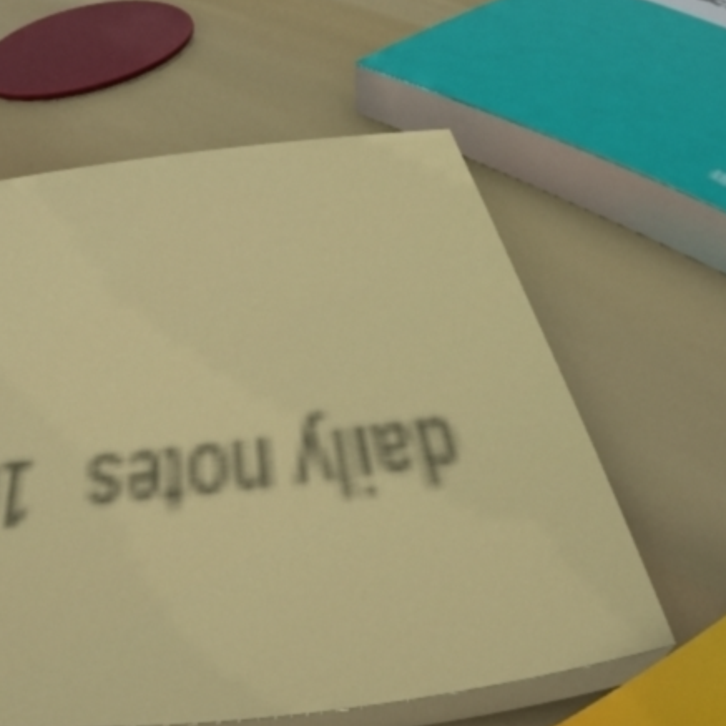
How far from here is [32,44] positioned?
0.273 meters

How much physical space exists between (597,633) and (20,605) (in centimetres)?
8.5

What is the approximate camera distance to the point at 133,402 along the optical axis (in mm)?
132

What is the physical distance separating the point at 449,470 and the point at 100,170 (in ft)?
0.399

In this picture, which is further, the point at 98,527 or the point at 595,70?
the point at 595,70

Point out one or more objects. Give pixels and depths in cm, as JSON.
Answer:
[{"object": "beige notebook", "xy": [118, 467], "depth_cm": 12.2}, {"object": "red coaster", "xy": [27, 70], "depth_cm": 25.5}]

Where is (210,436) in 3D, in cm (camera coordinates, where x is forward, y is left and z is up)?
(12.7, 2.6, -1.2)

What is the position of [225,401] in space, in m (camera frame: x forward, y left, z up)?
(0.132, 0.024, -0.007)

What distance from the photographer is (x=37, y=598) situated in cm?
10.6

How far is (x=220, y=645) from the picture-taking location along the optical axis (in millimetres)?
101

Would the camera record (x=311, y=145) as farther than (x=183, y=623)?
Yes

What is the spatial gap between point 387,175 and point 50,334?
0.086 m

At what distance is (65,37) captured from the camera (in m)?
0.275

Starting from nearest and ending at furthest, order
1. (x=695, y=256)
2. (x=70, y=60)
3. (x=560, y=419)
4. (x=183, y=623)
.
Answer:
(x=183, y=623) → (x=560, y=419) → (x=695, y=256) → (x=70, y=60)

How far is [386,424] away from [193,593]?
0.043 meters

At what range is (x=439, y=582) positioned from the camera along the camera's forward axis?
10.8 cm

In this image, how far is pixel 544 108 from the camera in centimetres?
19.7

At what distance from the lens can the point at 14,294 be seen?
0.152 m
